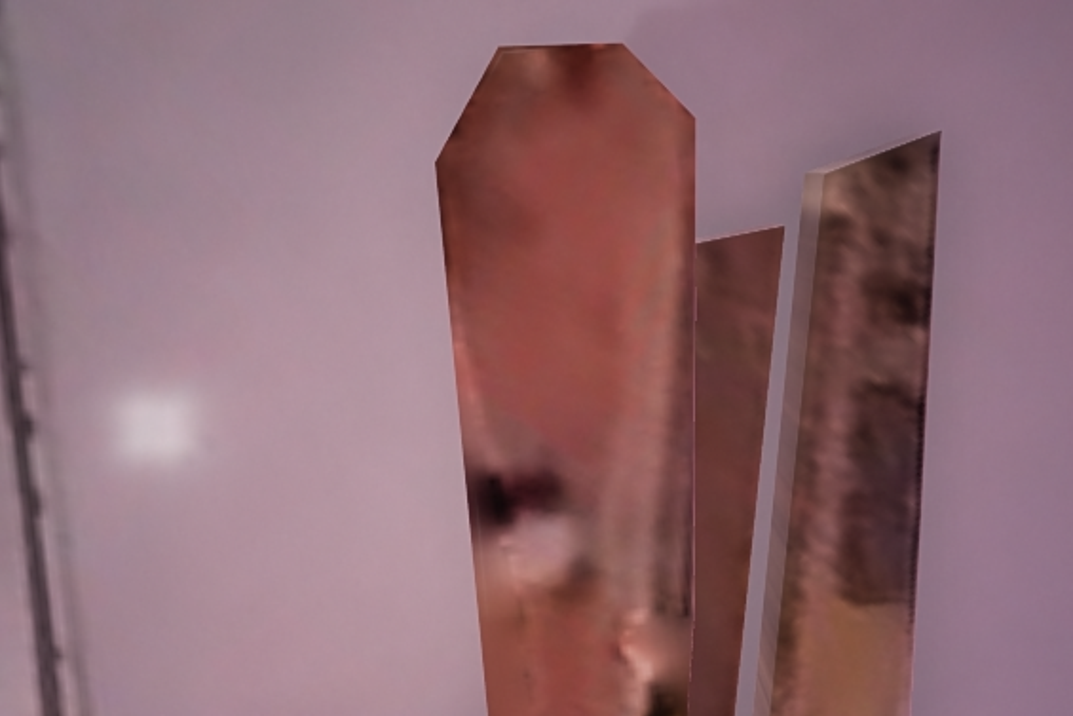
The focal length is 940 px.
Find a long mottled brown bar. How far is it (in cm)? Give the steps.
Position in the image: (838, 318)
Edge pixels: (773, 497), (922, 505)
Size in pixels = √((922 - 773)² + (505 - 497)²) = 149 px
Actual size ≈ 3.1 cm
Distance from the camera = focal length × actual size / size in pixels = 940 × 3.1 / 149 = 19.6 cm
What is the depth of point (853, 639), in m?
0.196
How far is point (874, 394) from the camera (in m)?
0.183
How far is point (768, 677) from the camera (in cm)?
20.5
